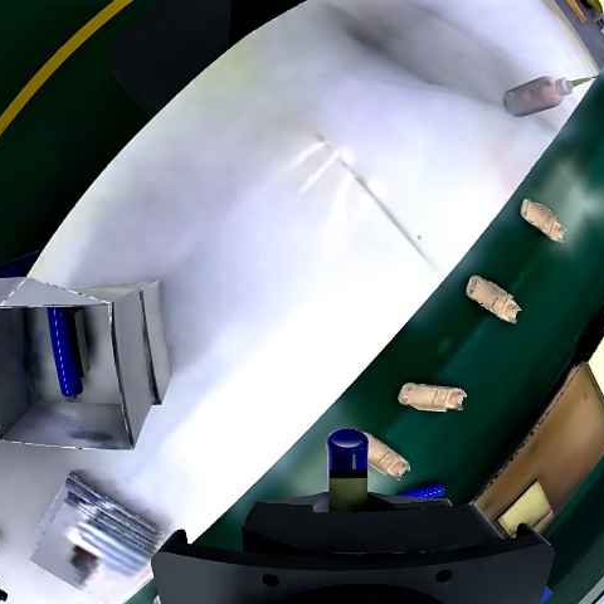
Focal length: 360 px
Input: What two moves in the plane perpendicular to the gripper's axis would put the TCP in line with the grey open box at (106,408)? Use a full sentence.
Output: The alignment correction needed for the grey open box at (106,408) in the gripper frame is 6.9 inches left and 1.2 inches up.
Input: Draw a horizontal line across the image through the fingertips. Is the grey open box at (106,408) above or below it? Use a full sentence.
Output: In the image, the grey open box at (106,408) is above the fingertips.
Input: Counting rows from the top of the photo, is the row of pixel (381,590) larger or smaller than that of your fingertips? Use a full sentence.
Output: The row number is larger for pixel (381,590).
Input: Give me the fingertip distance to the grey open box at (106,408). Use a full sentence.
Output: The gap between the jaw tips and the grey open box at (106,408) is about 7.2 inches.
